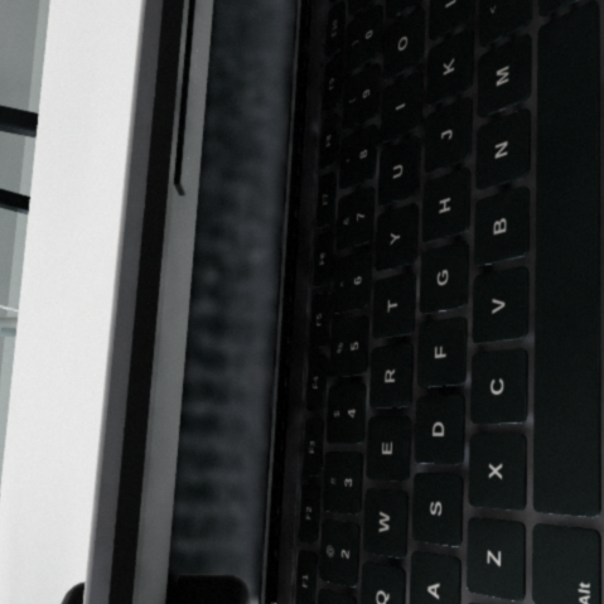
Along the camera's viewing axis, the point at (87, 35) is 52 cm out.
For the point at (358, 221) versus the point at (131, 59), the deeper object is the point at (131, 59).
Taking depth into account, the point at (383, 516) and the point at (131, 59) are 32 cm apart.
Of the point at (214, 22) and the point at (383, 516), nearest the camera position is the point at (214, 22).
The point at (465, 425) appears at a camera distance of 20 cm.
